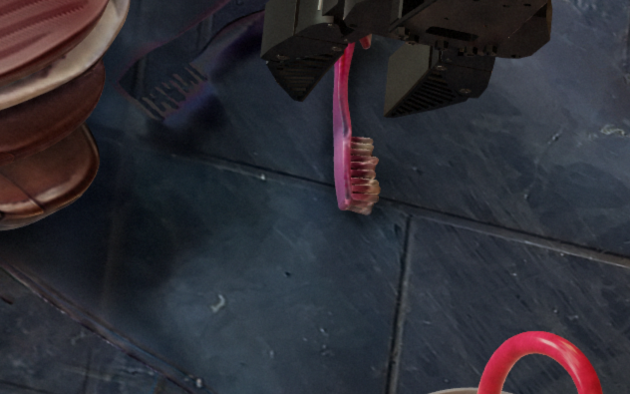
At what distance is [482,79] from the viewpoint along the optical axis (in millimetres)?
1844

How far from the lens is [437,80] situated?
1.853m

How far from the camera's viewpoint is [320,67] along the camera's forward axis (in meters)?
1.849

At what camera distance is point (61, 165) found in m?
1.828

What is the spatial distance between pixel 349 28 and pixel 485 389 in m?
0.178

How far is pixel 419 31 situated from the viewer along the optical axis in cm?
169.2

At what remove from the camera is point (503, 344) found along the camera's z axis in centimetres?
169.9

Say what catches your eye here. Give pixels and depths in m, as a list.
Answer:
- pink toothbrush (360, 164): 1.889 m

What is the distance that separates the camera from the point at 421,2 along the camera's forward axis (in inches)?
67.06

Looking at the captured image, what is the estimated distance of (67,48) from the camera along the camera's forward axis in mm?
1823

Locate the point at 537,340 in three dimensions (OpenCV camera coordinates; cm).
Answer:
(8.5, 5.5, 168.0)

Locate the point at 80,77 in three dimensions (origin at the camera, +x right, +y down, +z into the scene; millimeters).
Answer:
(-98, -50, 1835)
